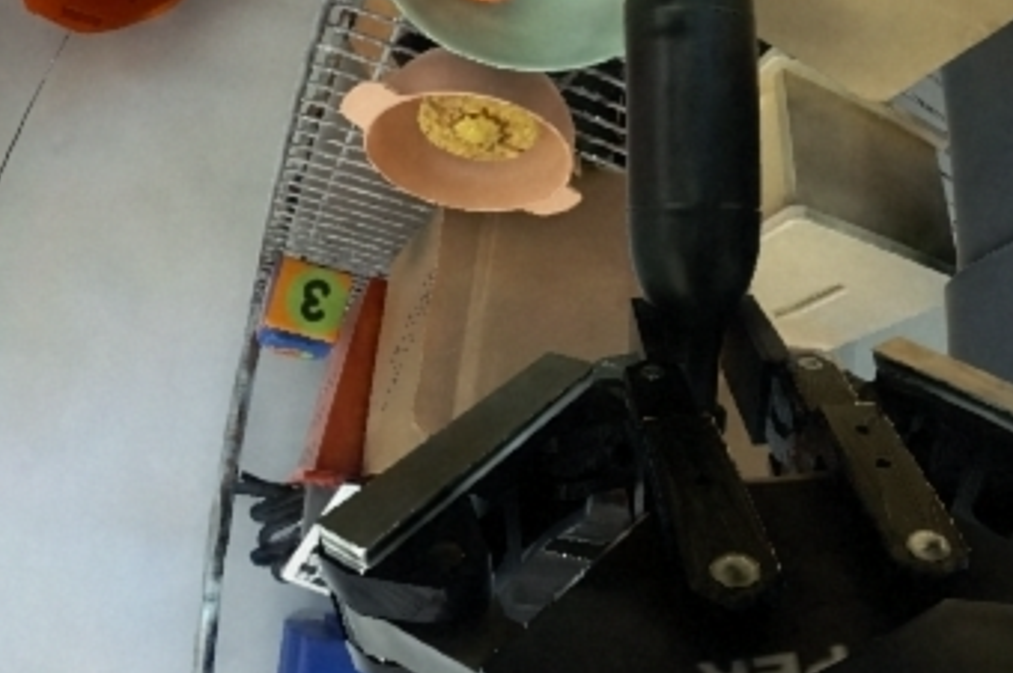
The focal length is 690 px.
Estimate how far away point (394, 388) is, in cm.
53.2
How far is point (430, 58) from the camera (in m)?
0.341
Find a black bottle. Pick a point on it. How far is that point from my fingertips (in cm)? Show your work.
Where the fingertips would meet: pixel (690, 332), depth ≈ 17.4 cm
Black bottle: pixel (668, 90), depth ≈ 14.9 cm
Ahead = object depth - fingertip depth = 14.9 - 17.4 = -2.5 cm
Right of the fingertips ≈ -0.9 cm
Down from the fingertips ≈ -5.5 cm
Total distance = √(ahead² + right² + down²) = √((-2.5)² + (-0.9)² + (-5.5)²) = 6.1 cm
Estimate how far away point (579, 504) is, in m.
0.126
